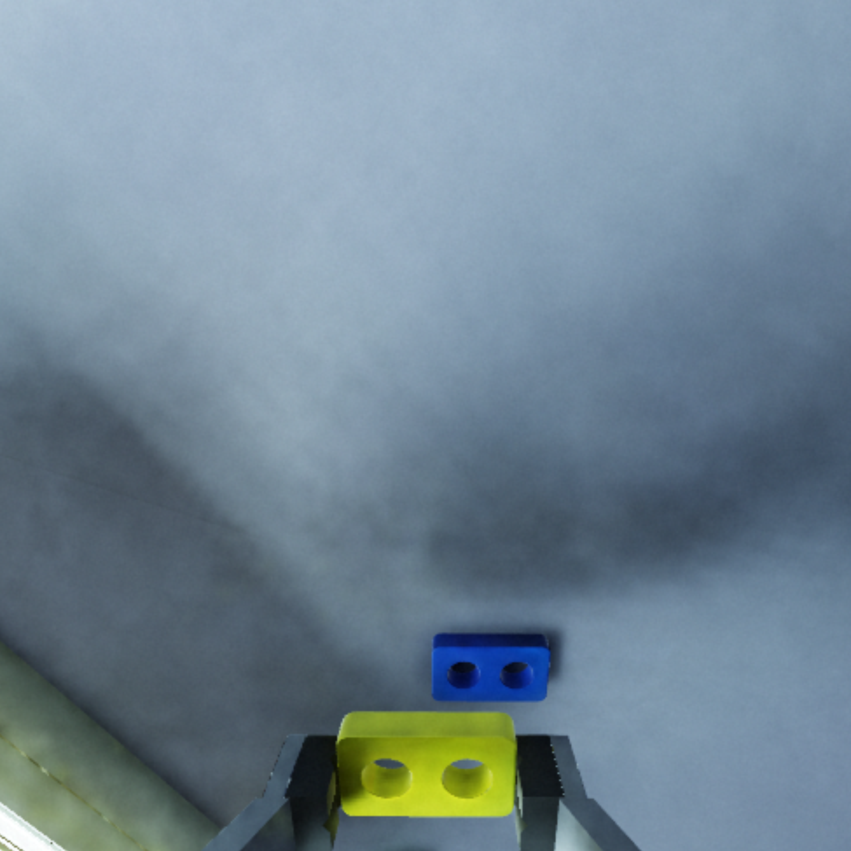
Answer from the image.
Query: Does reaching the blue block at (491,668) mean moving the hand left or right?
Result: right
Query: Advance the TCP 4 inches along its approach direction: would it remain short of the blue block at (491,668)?
Result: No
